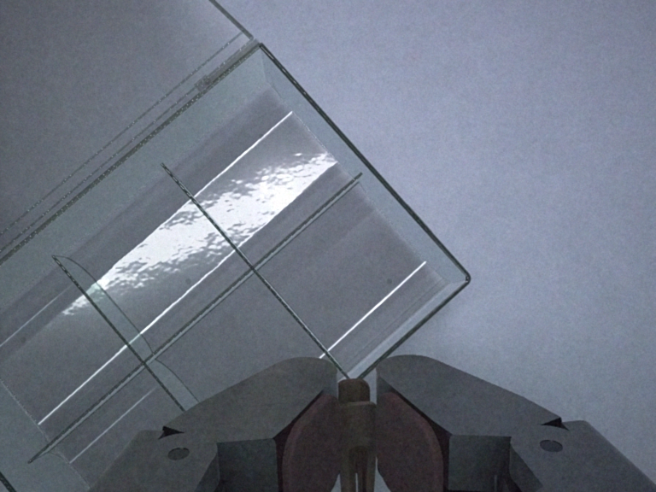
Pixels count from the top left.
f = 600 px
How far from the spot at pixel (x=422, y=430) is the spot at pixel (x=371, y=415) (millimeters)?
roughly 37 mm

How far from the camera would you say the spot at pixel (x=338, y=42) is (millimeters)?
roughly 277 mm

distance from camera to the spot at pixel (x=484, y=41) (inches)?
roughly 10.9 in

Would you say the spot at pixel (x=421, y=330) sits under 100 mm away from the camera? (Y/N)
N

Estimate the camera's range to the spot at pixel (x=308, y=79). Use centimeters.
roughly 27.6 cm

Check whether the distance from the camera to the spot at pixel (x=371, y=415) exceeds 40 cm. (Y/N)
N

